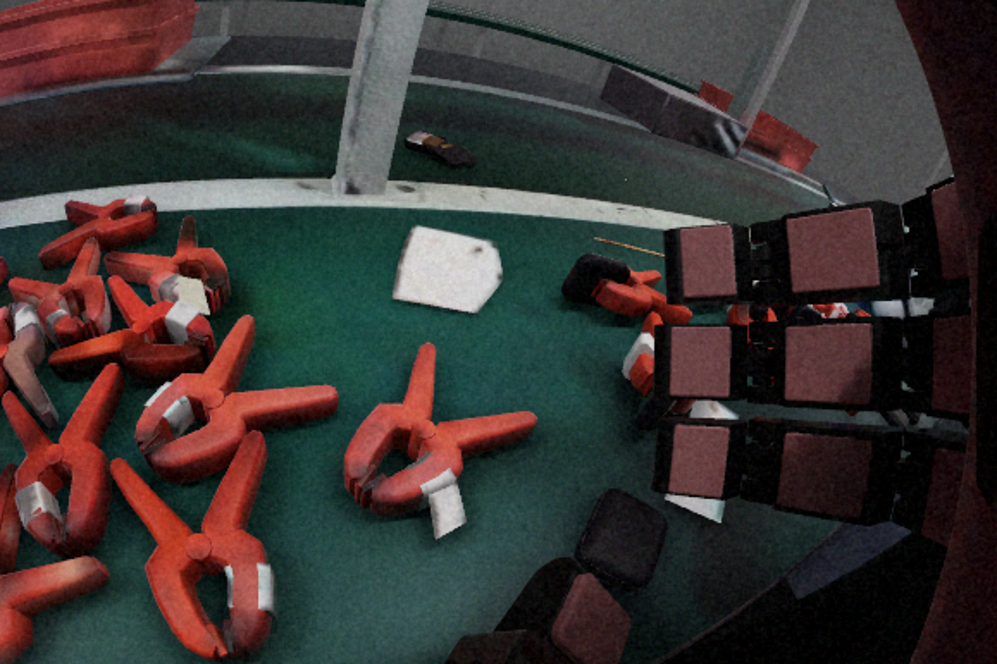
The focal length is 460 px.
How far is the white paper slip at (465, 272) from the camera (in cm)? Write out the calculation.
True size ~ 6.4 cm
Endpoints: (399, 260), (502, 279)
Size in the image = sqrt((502 - 399)**2 + (279 - 260)**2) = 105 px
Depth = focal length * true size / size in the image = 460 * 6.4 / 105 = 28.0 cm
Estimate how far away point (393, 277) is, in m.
0.259
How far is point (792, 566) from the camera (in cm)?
18.1
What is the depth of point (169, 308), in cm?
17.2
